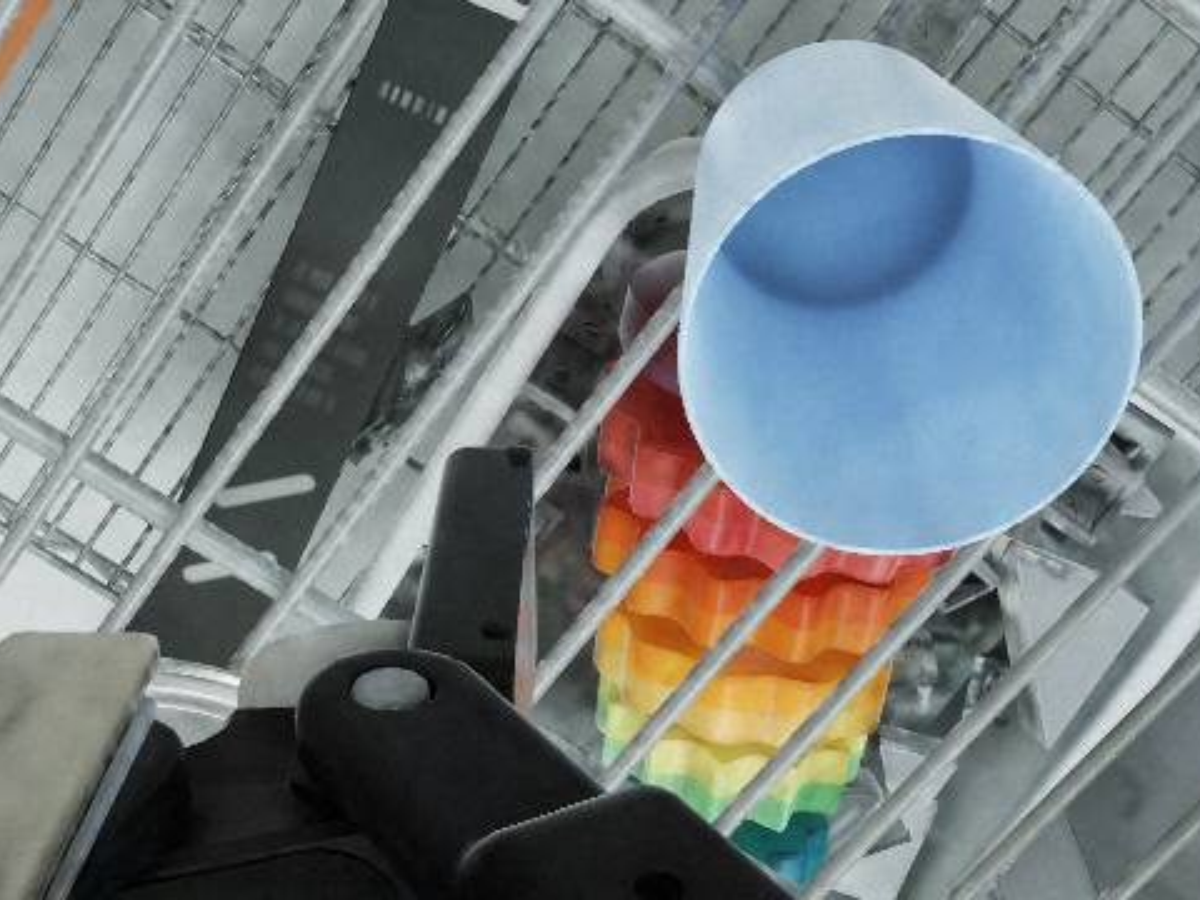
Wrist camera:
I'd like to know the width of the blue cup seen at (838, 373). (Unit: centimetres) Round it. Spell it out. Six centimetres
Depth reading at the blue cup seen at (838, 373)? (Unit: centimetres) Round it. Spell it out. Twenty-five centimetres
